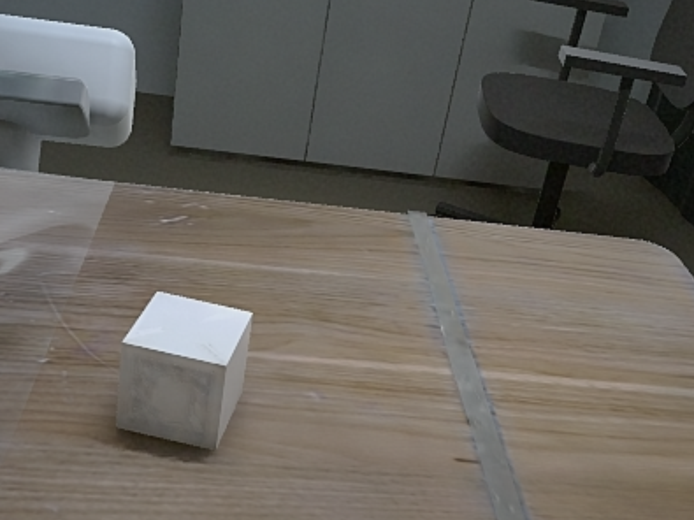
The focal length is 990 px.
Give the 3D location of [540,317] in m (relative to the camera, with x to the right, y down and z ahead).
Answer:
(0.135, 0.040, 0.686)

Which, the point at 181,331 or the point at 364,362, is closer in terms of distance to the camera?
the point at 181,331

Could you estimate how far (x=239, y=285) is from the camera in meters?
0.66

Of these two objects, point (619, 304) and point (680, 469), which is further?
point (619, 304)

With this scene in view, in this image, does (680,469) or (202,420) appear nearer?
(202,420)

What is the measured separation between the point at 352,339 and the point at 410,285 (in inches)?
3.56

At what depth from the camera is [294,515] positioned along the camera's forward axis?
0.48 m

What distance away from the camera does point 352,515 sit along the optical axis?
48.4 cm

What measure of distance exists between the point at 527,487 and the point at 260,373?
164 millimetres

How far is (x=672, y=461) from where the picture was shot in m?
0.56

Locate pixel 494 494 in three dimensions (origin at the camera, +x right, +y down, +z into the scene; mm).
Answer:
(77, 122, 514)

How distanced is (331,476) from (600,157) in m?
1.77

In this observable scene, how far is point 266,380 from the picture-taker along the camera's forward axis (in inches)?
22.44

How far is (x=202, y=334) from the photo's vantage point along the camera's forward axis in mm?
504

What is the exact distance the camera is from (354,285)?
0.68 meters

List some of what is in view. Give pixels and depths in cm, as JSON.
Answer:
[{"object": "small white box", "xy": [171, 355], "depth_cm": 48.6}]

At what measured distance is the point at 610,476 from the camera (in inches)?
21.34

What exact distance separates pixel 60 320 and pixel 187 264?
10.7cm
